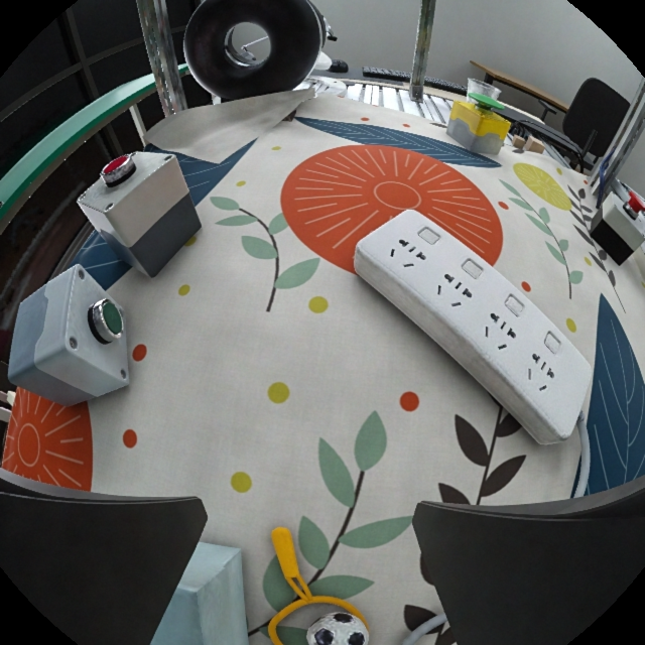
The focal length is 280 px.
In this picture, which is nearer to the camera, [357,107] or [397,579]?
[397,579]

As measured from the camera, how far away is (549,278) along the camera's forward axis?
218mm

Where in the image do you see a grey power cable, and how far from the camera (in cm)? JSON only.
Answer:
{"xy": [585, 435], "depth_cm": 12.9}

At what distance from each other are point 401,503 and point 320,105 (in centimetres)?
52.8

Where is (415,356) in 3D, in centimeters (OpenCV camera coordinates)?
(6.3, 2.3, 18.2)

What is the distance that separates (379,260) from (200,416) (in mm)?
157

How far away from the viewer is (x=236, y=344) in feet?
0.607

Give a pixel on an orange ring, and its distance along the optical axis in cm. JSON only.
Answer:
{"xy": [281, 544], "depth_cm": 12.2}

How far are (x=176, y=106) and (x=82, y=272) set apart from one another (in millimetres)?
329

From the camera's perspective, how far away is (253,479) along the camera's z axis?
14.5 cm

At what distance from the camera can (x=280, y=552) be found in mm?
119

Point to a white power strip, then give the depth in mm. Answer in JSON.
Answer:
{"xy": [529, 367], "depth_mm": 145}

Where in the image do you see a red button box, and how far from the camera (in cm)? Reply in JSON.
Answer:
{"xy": [614, 223], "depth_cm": 21.4}

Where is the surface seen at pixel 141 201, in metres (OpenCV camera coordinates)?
(-0.135, -0.091, 0.164)

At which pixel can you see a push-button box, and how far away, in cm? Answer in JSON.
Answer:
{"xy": [488, 129], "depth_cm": 29.2}

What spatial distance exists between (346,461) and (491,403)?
107 mm

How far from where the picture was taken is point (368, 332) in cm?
19.1

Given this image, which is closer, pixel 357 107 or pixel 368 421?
pixel 368 421

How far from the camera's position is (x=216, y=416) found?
0.162 m

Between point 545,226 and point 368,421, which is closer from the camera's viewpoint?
point 368,421

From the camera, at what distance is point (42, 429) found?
14.3cm

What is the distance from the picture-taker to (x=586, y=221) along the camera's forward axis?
280 mm
